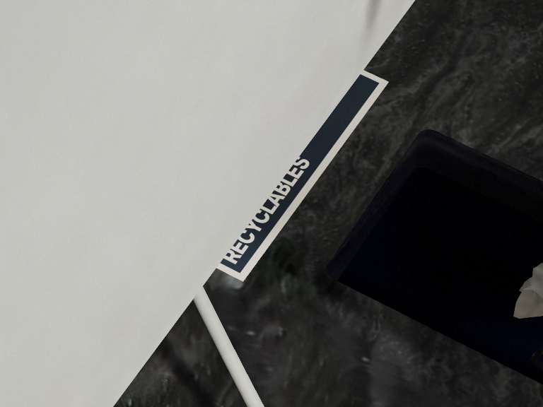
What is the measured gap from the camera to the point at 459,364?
103.9cm

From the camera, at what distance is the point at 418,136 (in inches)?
44.90

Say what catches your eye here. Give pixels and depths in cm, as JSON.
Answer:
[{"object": "white power cable", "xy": [228, 359], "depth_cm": 97.5}]

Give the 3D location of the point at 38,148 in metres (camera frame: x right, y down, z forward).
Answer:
(-0.049, -0.012, 0.376)

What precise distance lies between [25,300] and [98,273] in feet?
0.12

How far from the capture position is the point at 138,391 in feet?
3.35

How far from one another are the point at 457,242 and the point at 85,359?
3.125 ft

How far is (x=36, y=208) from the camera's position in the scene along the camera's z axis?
389mm

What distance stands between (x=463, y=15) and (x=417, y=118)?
96 millimetres

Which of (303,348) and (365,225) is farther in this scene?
(365,225)

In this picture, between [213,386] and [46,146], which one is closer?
[46,146]

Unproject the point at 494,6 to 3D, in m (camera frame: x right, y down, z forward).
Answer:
(0.149, -0.132, 1.205)

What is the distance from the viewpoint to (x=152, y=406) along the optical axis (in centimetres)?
101.5

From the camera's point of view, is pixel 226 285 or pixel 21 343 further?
pixel 226 285

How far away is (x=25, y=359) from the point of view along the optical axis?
422 millimetres

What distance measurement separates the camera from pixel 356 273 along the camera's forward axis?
4.921 feet

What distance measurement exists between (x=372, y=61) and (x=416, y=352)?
0.22 metres

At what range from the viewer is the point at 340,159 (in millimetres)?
1124
